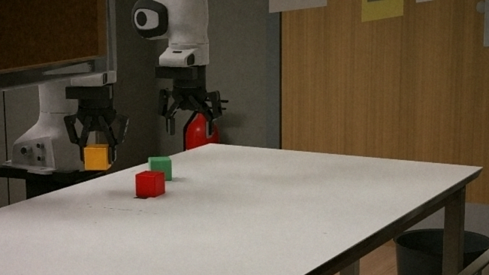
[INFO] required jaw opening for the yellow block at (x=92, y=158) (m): 0.05
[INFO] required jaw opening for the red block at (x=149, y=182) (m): 0.06
